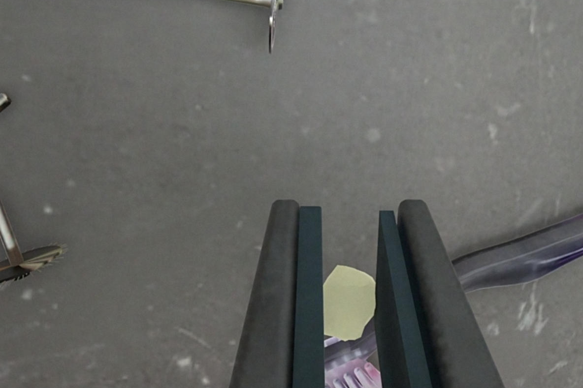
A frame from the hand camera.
The wire wheel brush bur at <39, 255> is located 0.068m from the end effector's fingertips.
To be in line with the purple toothbrush at <520, 256>, the fingertips should slide 0.045m to the right.
In the pointing direction, the distance still to close between the jaws and the purple toothbrush at <520, 256> is 0.046m.
